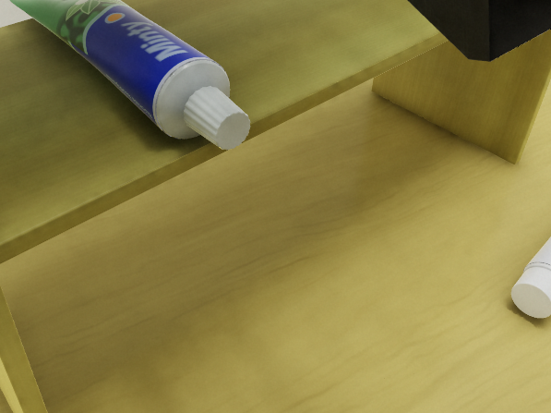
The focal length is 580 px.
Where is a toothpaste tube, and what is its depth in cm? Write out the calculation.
Position in the image: (116, 54)
Endpoints: (98, 70), (144, 16)
Size in pixels = √((144 − 98)² + (70 − 16)²) = 71 px
True size ≈ 3.0 cm
Distance from the camera = focal length × true size / size in pixels = 580 × 3.0 / 71 = 24.5 cm
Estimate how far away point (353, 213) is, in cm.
43.8
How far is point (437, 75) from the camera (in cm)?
50.6
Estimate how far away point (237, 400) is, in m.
0.321
